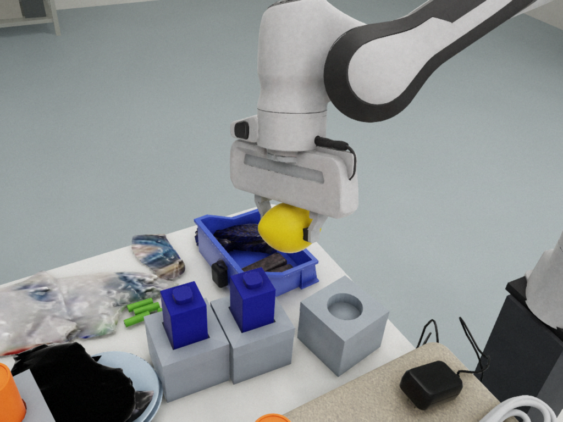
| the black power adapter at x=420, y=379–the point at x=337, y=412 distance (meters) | 0.11 |
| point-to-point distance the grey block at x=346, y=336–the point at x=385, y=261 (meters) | 1.35 |
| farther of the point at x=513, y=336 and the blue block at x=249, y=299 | point at x=513, y=336 |
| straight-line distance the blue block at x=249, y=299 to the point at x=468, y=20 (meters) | 0.42 |
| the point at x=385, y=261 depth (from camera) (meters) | 2.08 |
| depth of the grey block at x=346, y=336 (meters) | 0.76 |
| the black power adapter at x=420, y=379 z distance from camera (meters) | 0.70 |
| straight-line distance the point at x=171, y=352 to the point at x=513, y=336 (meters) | 0.71 |
